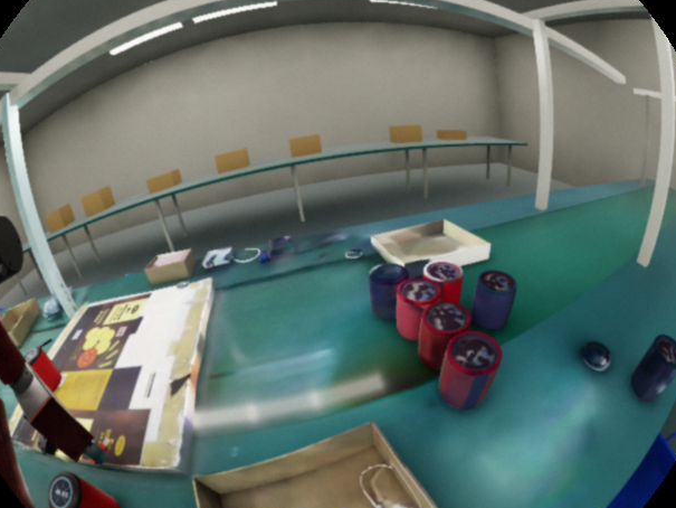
What's the distance to pixel column 266, row 257 from the camera position?
A) 0.78 m B) 0.43 m
A
Checking: how far is the blue speaker at column 489, row 304 from my camera right now?
A) 0.41 m B) 0.28 m
A
So how far away from us is pixel column 508, row 423 in this picture?
A) 0.59 m B) 0.87 m C) 0.40 m D) 0.27 m
D
How far is the red speaker at column 444, row 326 from where the picture was taken?
A) 0.10 m B) 0.19 m C) 0.70 m D) 0.36 m
D
Tell me how far into the scene the small carton at column 181, row 265 sits, measured from the camera.
A) 0.74 m B) 1.43 m
A
Quick one: depth of pixel column 85, row 347?
A) 0.27 m B) 0.74 m C) 0.45 m D) 0.16 m
C
How much extra depth does pixel column 596, row 309 have over pixel column 142, row 453?
A) 0.56 m B) 0.16 m C) 0.30 m
B
the depth at pixel column 605, row 330?
A) 0.35 m B) 0.55 m
A
